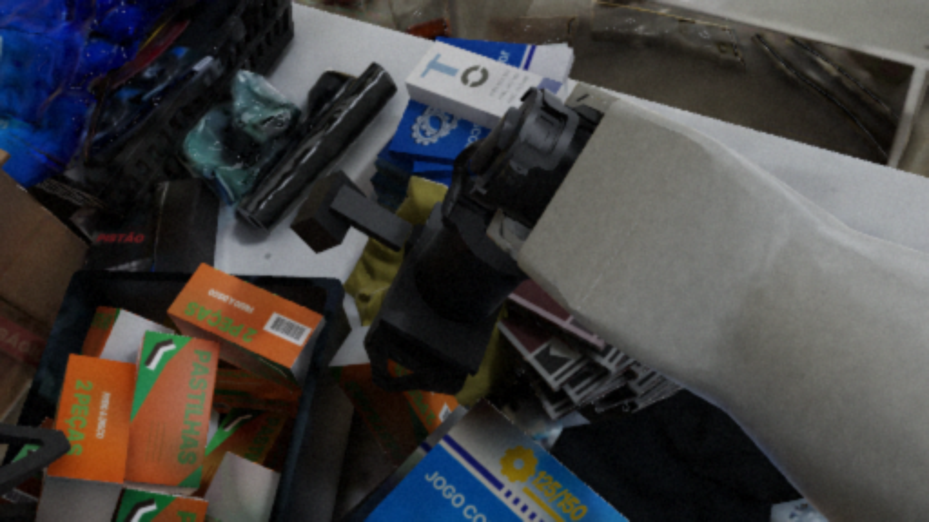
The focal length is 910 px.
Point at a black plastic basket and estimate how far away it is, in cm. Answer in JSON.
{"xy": [265, 46], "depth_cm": 94.2}
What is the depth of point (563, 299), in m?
0.38
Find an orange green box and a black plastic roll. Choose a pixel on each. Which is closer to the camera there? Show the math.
Orange green box: pixel (225, 307), depth ≈ 64.0 cm
Black plastic roll: pixel (294, 165), depth ≈ 84.1 cm
Depths: 64.0 < 84.1
Closer: orange green box
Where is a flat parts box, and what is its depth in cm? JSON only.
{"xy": [430, 138], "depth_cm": 74.2}
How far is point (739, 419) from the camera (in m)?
0.33
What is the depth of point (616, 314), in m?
0.36
